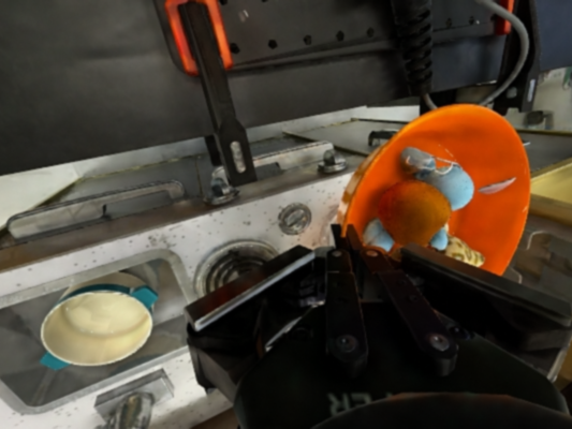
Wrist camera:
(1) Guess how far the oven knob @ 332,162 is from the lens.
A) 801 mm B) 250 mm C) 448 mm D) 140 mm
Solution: C
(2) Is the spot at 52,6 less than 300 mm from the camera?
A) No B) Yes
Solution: B
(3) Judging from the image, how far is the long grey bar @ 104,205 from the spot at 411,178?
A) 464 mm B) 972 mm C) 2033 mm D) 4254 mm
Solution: A
